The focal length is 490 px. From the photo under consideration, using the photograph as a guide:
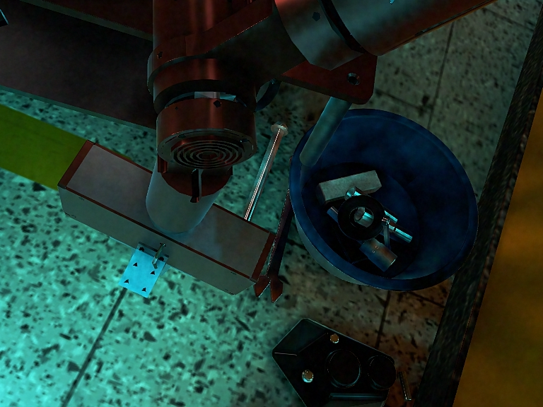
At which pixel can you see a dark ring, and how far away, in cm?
[363,202], 62.3 cm

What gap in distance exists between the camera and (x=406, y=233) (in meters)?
0.650

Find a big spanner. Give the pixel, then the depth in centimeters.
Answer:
(272, 268), 61.2 centimeters

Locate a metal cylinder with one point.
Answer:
[399,232]

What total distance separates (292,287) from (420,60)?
472 millimetres

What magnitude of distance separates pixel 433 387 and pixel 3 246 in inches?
20.14

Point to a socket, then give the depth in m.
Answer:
(380,253), 0.608 m

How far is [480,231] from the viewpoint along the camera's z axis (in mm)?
673

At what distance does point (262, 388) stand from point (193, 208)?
1.083 ft

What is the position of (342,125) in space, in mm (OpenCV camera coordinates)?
(91, -101, 636)

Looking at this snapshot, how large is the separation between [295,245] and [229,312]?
0.406ft

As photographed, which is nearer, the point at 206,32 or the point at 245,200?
the point at 206,32

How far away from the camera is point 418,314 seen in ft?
2.089

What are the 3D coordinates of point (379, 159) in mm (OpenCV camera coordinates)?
(152, -62, 697)

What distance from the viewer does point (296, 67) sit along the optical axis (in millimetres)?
414

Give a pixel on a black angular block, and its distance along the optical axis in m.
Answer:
(315,355), 0.536 m

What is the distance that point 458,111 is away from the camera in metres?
0.807

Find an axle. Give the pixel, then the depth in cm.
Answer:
[261, 176], 65.1 cm

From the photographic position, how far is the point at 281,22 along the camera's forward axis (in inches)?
8.55

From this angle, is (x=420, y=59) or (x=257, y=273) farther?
(x=420, y=59)

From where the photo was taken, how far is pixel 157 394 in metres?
0.528

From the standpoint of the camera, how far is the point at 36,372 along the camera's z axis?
511 millimetres

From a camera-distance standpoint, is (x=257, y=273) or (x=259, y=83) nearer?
(x=259, y=83)
